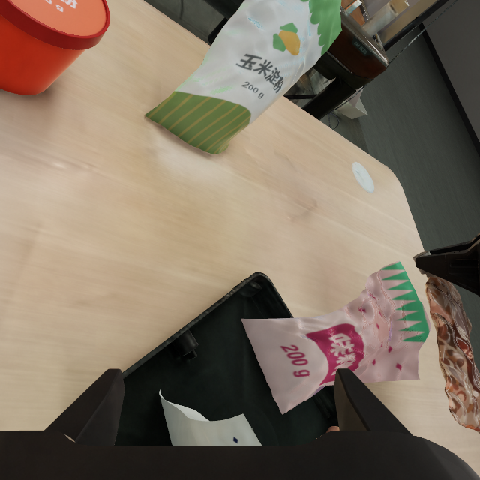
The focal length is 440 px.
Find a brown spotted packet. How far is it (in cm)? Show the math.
Location: (449, 319)
Endpoints: (438, 356), (472, 349)
Size in pixels = √((472 - 438)² + (356 - 349)²) = 35 px
Physical size ≈ 3.5 cm
Distance from the camera = focal length · physical size / size in pixels = 440 · 3.5 / 35 = 44.0 cm
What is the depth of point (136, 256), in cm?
45.4
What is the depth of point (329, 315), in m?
0.425
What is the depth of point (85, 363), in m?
0.369
